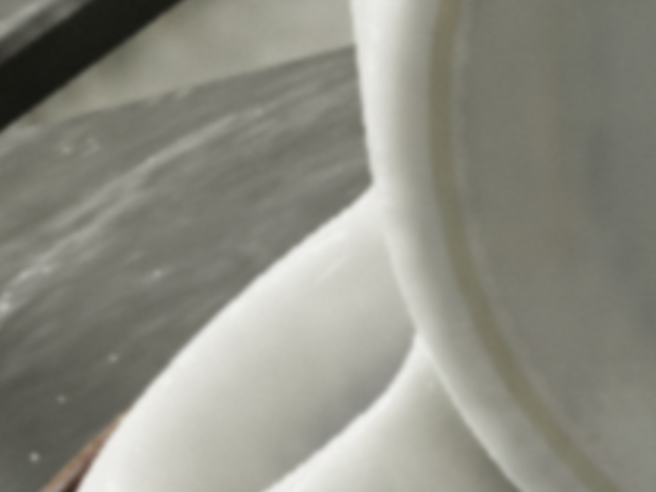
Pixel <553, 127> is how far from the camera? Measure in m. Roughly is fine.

0.37

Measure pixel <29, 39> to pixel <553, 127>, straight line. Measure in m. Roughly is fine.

0.44

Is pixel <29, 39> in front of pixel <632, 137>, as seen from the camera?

No.

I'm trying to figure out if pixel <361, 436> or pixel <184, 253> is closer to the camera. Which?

pixel <361, 436>

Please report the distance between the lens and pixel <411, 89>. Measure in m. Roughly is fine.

0.37

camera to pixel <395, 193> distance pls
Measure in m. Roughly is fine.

0.37

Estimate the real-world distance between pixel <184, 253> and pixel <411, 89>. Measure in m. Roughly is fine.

0.27

